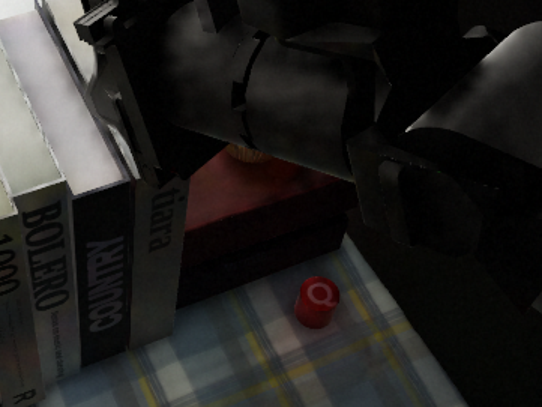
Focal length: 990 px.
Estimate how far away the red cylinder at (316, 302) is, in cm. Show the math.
Real size ≈ 3.9 cm
Endpoints: (309, 327), (325, 277)
Apparent size = sqrt((325 - 309)^2 + (327 - 277)^2) = 52 px
Depth = focal length * real size / apparent size = 990 * 3.9 / 52 = 74.2 cm
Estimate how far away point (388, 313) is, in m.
0.754
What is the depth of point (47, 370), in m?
0.691
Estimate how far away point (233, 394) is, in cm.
71.2
